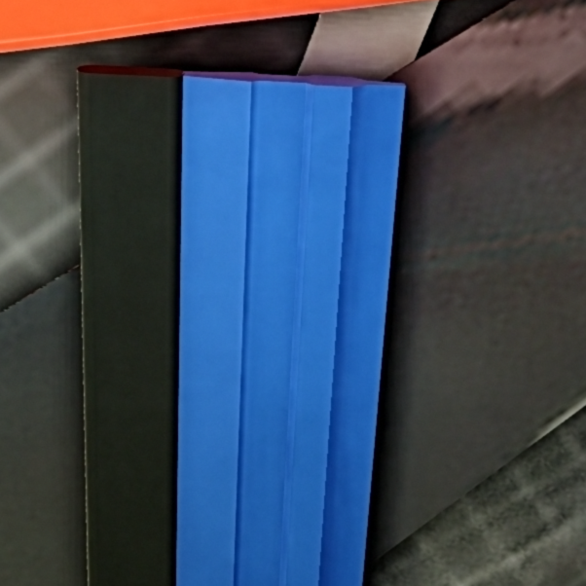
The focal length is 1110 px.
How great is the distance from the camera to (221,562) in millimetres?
172

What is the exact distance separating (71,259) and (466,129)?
60 mm

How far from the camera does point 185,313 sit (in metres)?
0.156

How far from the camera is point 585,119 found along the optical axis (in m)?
0.149

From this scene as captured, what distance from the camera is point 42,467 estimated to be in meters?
0.172

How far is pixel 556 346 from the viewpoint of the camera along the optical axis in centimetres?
16.4

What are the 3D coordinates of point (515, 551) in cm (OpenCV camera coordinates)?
(3.6, 4.2, 18.3)

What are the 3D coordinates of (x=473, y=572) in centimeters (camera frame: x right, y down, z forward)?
(3.0, 4.6, 18.5)

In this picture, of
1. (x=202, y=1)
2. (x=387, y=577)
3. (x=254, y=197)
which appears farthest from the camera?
(x=387, y=577)

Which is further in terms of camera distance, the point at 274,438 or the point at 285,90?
the point at 274,438

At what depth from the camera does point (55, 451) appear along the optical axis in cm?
17.1

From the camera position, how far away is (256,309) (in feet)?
0.508

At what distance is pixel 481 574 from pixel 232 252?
0.074m

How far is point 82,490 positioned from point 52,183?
0.158ft

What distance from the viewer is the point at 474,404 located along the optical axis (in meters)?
0.168

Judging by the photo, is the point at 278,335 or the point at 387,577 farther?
the point at 387,577

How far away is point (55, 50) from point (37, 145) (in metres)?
0.014

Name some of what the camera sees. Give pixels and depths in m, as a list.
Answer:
- blue black ridged block (237, 487): 0.166 m
